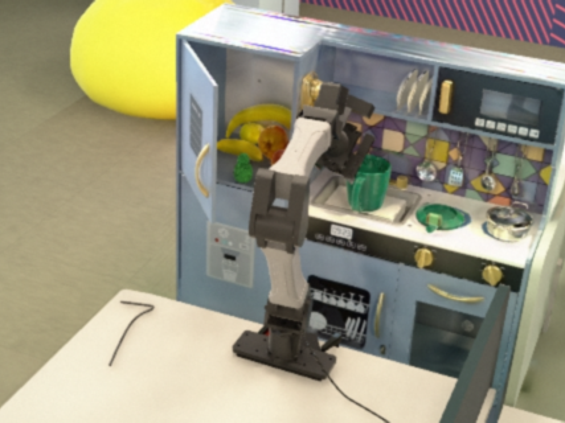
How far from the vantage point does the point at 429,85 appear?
7.063 ft

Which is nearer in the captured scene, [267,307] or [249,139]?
[267,307]

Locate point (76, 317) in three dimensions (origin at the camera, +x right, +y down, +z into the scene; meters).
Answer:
(-0.681, 0.351, 3.397)

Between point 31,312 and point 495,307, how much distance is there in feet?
6.515

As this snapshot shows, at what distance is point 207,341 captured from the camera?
2080 millimetres

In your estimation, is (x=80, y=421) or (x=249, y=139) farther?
(x=249, y=139)

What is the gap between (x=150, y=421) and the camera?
1865mm

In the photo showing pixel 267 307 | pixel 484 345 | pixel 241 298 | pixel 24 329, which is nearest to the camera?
pixel 484 345

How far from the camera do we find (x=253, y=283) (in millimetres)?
2393

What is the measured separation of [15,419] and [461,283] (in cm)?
94.3

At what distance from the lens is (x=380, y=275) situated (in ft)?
7.370

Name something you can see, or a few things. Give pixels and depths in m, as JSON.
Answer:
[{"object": "microwave door", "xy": [498, 94], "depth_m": 2.099}, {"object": "yellow fruit", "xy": [245, 146], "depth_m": 2.379}, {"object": "silver pot lid", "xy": [518, 214], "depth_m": 2.198}, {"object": "green pineapple", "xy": [244, 173], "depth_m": 2.271}]

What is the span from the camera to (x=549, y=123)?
2.075 metres

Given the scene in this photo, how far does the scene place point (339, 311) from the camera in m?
2.332

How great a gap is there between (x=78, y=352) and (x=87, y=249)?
177.5cm

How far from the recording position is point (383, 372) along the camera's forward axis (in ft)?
6.636

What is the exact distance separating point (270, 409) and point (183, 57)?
2.511 feet

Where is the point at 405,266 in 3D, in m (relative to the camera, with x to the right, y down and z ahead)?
(0.263, 0.117, 2.211)
